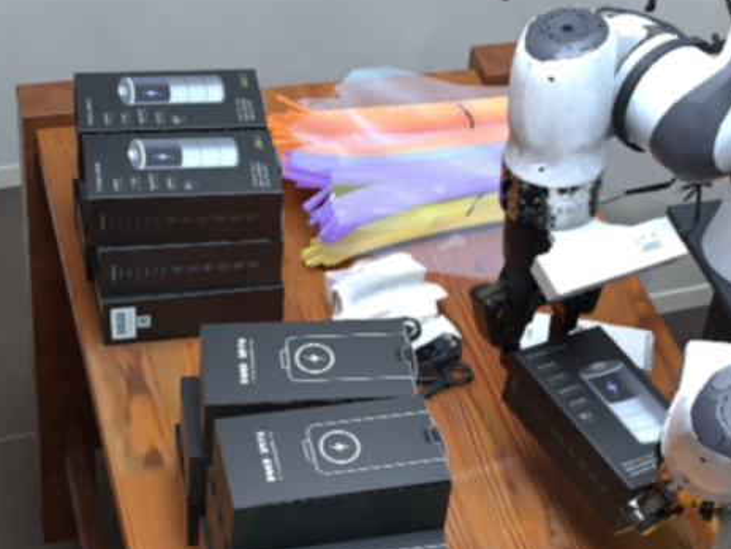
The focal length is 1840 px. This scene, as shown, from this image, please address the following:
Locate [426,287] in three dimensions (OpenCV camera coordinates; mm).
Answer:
(64, 13, 1917)

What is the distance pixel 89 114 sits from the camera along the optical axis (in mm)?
1828

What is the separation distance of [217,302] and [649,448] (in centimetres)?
47.8

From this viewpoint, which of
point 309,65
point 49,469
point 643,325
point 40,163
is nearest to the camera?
point 643,325

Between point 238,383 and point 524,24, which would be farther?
point 524,24

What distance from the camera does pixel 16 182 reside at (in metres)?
3.161

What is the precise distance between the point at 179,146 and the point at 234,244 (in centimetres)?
11.1

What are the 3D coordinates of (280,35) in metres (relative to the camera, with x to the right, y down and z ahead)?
(-0.146, -0.411, 3.161)

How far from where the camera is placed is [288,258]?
1.970 meters

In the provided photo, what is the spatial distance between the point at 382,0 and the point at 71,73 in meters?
0.550

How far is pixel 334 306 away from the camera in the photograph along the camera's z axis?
6.220ft

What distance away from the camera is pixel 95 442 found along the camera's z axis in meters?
2.488

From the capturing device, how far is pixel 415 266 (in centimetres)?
189.8

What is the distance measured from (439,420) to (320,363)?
9.93 inches

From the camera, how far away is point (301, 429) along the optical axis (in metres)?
1.527

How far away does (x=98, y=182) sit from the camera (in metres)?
1.750

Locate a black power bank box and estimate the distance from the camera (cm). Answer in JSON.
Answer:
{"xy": [600, 394], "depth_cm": 164.5}

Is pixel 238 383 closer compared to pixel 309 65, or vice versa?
pixel 238 383
